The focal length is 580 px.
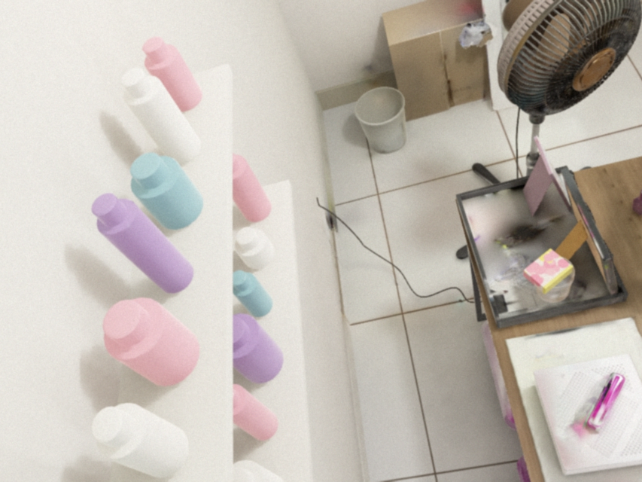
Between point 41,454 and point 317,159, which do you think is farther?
point 317,159

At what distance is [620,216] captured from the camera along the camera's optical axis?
4.968 ft

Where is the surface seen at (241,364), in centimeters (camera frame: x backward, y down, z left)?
(-91.6, 19.5, 12.5)

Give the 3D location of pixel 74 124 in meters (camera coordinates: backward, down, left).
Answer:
(-0.722, -0.146, 0.309)

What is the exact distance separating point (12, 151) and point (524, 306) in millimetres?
1205

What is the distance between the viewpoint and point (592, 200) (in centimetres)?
155.8

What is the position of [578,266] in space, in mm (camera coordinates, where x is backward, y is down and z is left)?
(-1460, 64, -634)

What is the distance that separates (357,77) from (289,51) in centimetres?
54.1

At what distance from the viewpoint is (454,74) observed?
2657 millimetres

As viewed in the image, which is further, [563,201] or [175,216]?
[563,201]

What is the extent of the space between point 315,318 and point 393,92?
4.344ft

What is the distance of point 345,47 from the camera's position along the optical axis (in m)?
2.78

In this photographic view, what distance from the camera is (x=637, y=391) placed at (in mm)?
1216

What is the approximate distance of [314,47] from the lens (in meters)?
2.76

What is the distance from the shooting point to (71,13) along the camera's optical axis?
2.542 ft

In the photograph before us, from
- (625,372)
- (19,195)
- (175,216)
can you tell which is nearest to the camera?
(19,195)

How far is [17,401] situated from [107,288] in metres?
0.21

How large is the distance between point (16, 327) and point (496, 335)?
115.5 cm

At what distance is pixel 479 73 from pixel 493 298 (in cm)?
153.7

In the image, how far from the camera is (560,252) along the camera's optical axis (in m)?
1.46

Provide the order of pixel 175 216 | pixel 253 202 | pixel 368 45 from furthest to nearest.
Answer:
pixel 368 45
pixel 253 202
pixel 175 216

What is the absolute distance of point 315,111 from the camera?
9.445 ft

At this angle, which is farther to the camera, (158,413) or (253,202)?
(253,202)
